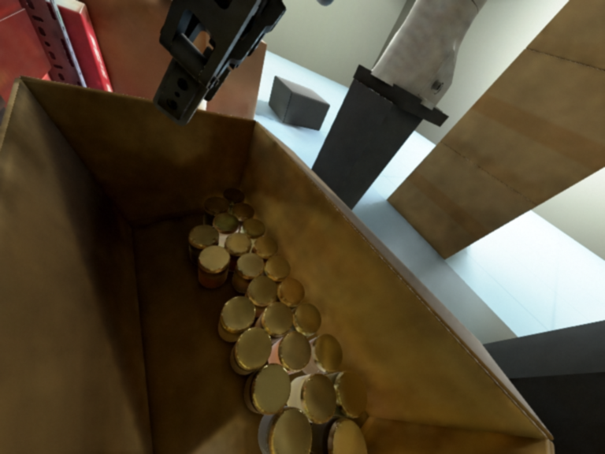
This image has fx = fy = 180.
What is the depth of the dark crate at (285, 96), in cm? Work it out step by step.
True size ≈ 37.9 cm
Opposite edges: (270, 95), (325, 116)
Size in pixels = √((325 - 270)² + (116 - 95)²) = 59 px
Depth = focal length × true size / size in pixels = 180 × 37.9 / 59 = 115.6 cm
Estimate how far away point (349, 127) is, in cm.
46.4
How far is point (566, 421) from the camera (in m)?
0.24
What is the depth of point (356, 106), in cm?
44.0
